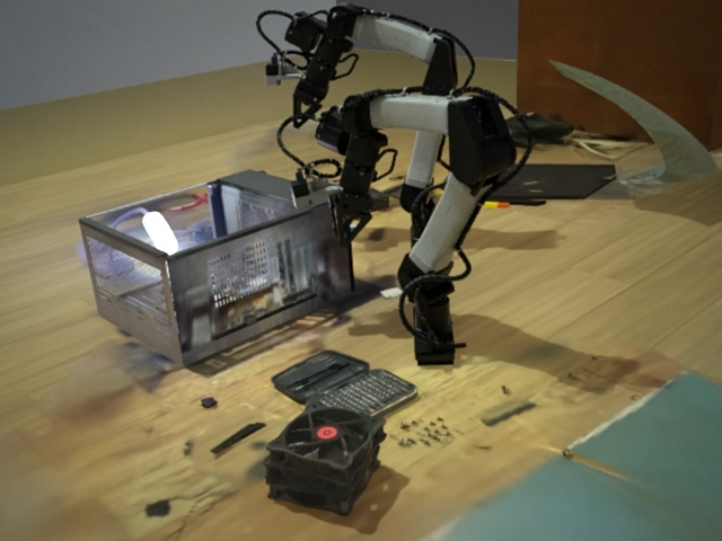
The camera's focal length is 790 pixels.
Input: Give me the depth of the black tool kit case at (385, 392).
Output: I'd estimate 1.26 m.
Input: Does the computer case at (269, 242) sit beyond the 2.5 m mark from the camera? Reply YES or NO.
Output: NO
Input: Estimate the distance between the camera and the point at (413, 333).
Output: It's roughly 1.34 m from the lens.
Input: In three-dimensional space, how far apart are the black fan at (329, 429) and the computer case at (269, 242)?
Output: It's about 0.51 m.
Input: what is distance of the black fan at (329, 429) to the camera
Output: It's roughly 1.06 m from the lens.
